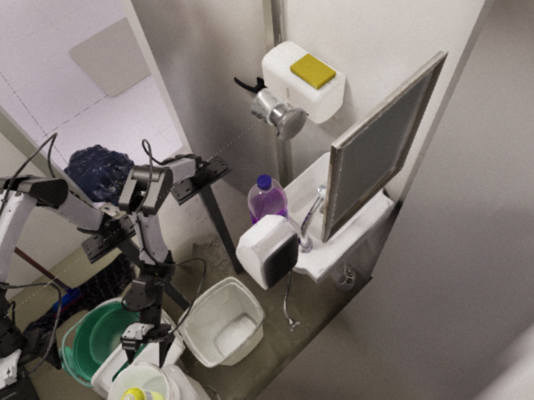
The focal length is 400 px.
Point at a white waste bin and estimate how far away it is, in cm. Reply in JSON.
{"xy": [231, 297], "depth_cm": 180.0}
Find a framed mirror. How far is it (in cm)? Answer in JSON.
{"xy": [395, 132], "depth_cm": 82.6}
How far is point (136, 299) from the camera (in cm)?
96.2
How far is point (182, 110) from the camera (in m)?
2.10
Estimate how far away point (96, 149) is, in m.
2.45
